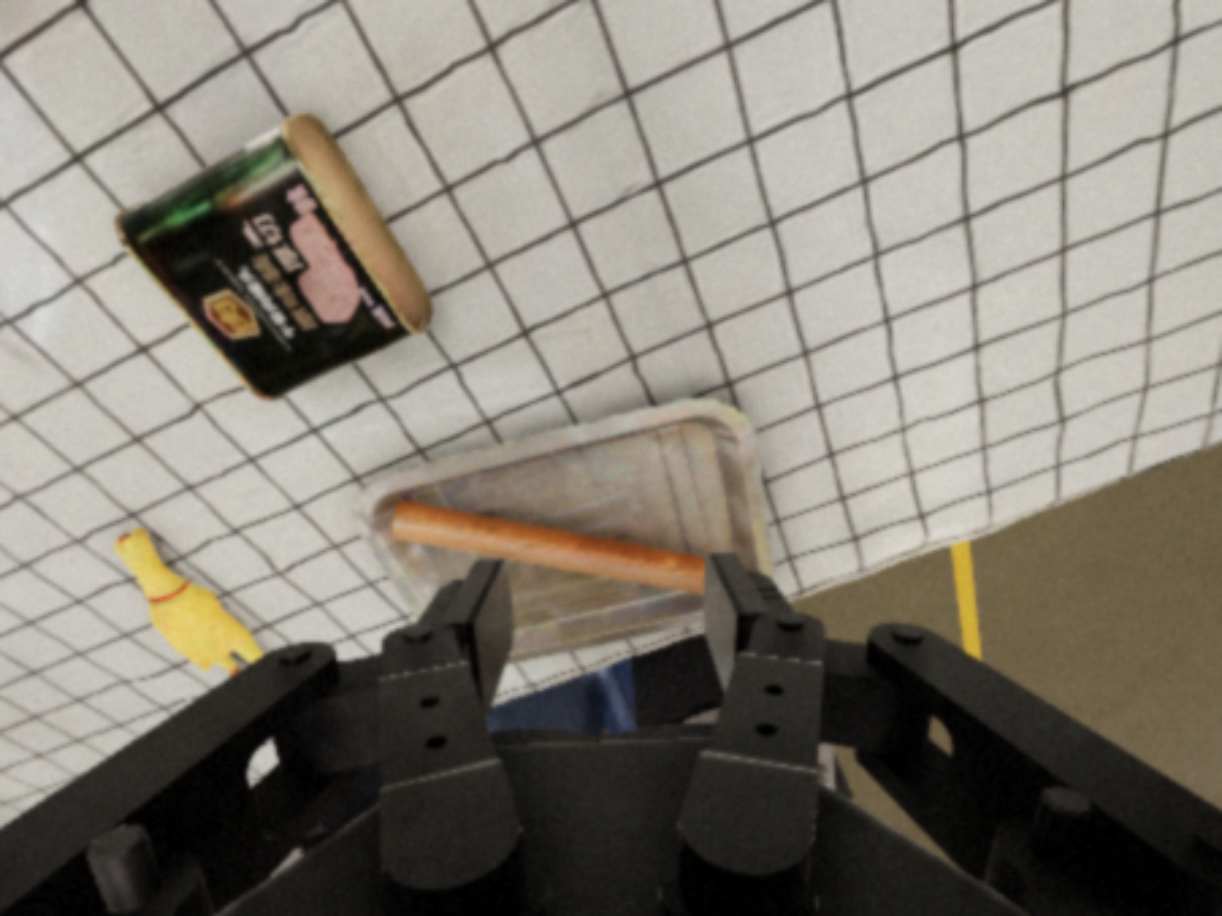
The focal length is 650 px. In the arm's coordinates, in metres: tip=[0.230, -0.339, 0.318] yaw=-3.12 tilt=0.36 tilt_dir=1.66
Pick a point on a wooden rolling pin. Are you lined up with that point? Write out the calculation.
Wooden rolling pin: pixel (456, 529)
Spot straight below the gripper: (592, 277)
Offset right in the picture ≈ -0.092 m
Offset up in the picture ≈ -0.142 m
Picture right, in the arm's axes = (cos(yaw), sin(yaw)) = (cos(-3.12), sin(-3.12)) = (-1.000, -0.022)
Picture up, in the arm's axes = (-sin(yaw), cos(yaw)) = (0.022, -1.000)
Move = offset right × picture right + offset up × picture up = -0.092 × (-1.000, -0.022) + (-0.142) × (0.022, -1.000) = (0.089, 0.144) m
Target = tip + move = (0.230, -0.339) + (0.089, 0.144) = (0.319, -0.195) m
Distance to move = √(0.089² + 0.144²) = 0.169 m
Lined up (within 0.02 m)? 0.169 ≥ 0.02, so no
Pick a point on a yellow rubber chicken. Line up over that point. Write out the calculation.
Yellow rubber chicken: pixel (185, 608)
Spot straight below the gripper: (592, 277)
Offset right in the picture ≈ -0.283 m
Offset up in the picture ≈ -0.202 m
Picture right, in the arm's axes = (cos(yaw), sin(yaw)) = (cos(-3.12), sin(-3.12)) = (-1.000, -0.022)
Picture up, in the arm's axes = (-sin(yaw), cos(yaw)) = (0.022, -1.000)
Move = offset right × picture right + offset up × picture up = -0.283 × (-1.000, -0.022) + (-0.202) × (0.022, -1.000) = (0.279, 0.208) m
Target = tip + move = (0.230, -0.339) + (0.279, 0.208) = (0.509, -0.131) m
Distance to move = √(0.279² + 0.208²) = 0.348 m
Lined up before the move (within 0.02 m)? 0.348 ≥ 0.02, so no
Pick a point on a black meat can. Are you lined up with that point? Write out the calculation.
Black meat can: pixel (237, 258)
Spot straight below the gripper: (592, 277)
Offset right in the picture ≈ -0.151 m
Offset up in the picture ≈ 0.025 m
Picture right, in the arm's axes = (cos(yaw), sin(yaw)) = (cos(-3.12), sin(-3.12)) = (-1.000, -0.022)
Picture up, in the arm's axes = (-sin(yaw), cos(yaw)) = (0.022, -1.000)
Move = offset right × picture right + offset up × picture up = -0.151 × (-1.000, -0.022) + 0.025 × (0.022, -1.000) = (0.152, -0.022) m
Target = tip + move = (0.230, -0.339) + (0.152, -0.022) = (0.382, -0.361) m
Distance to move = √(0.152² + (-0.022)²) = 0.154 m
Lined up (within 0.02 m)? 0.154 ≥ 0.02, so no
